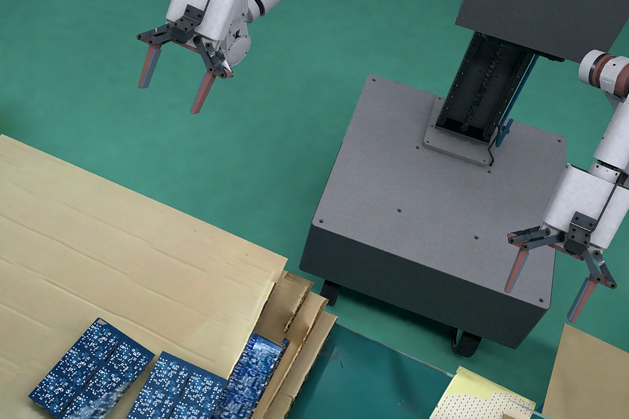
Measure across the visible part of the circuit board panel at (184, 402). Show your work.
Actual size ≈ 9.5 cm
Endpoints: (144, 384), (211, 415)
Size in pixels = √((211 − 144)² + (415 − 384)²) = 74 px
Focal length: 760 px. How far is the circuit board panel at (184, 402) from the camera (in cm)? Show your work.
Distance from the camera = focal length × actual size ÷ size in pixels = 760 × 9.5 ÷ 74 = 97.6 cm
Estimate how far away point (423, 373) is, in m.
1.163
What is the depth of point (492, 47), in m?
1.770
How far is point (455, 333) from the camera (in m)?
2.021
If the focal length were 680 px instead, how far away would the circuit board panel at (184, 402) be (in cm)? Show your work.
Distance from the camera = focal length × actual size ÷ size in pixels = 680 × 9.5 ÷ 74 = 87.3 cm
